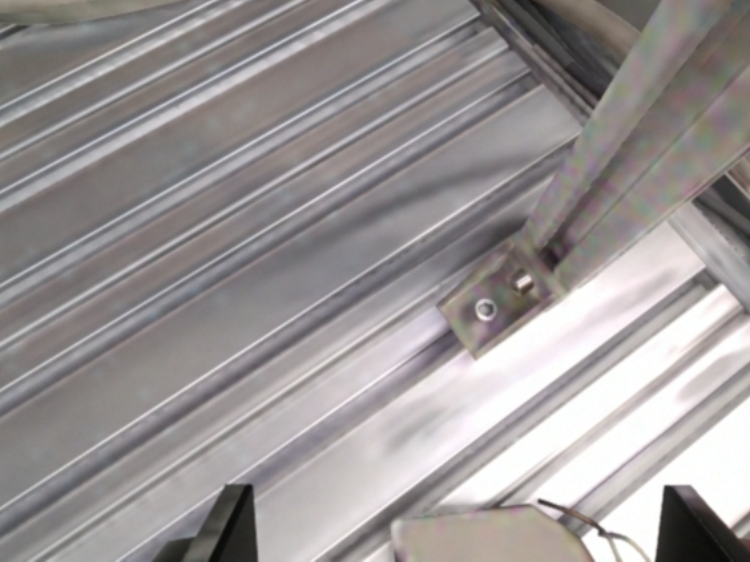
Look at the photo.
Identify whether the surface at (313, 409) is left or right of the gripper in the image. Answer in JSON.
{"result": "left"}
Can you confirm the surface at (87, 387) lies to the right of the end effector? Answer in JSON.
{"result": false}
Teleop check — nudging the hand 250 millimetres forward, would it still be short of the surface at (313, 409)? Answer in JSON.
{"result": false}
